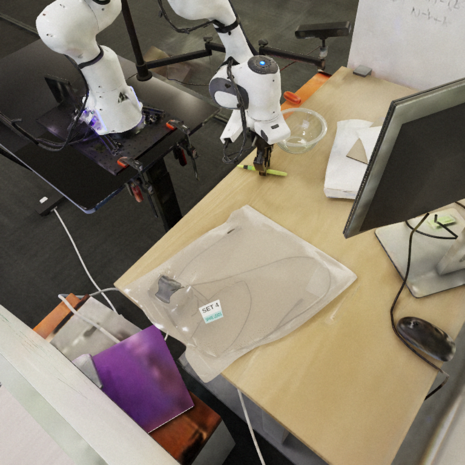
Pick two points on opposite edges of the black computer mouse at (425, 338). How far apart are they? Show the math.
True size ≈ 6.1 cm
Endpoints: (419, 349), (434, 325)
Size in the image = sqrt((434 - 419)^2 + (349 - 325)^2) = 28 px
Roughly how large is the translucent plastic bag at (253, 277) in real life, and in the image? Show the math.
True size ≈ 41.7 cm
Endpoints: (170, 335), (305, 241)
Size in the image = sqrt((305 - 170)^2 + (335 - 241)^2) = 165 px
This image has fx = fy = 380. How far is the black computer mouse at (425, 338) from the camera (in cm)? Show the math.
Distance = focal length * true size / size in the image = 380 * 6.1 / 28 = 82.8 cm
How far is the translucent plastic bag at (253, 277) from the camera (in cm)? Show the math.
Distance = focal length * true size / size in the image = 380 * 41.7 / 165 = 96.0 cm
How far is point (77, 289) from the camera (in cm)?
180.6
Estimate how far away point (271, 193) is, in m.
1.12
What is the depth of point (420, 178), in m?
0.66
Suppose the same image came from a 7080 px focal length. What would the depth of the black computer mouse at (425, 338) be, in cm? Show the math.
Distance = focal length * true size / size in the image = 7080 * 6.1 / 28 = 1542.4 cm
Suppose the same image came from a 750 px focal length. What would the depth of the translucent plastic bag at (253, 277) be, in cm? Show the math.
Distance = focal length * true size / size in the image = 750 * 41.7 / 165 = 189.5 cm
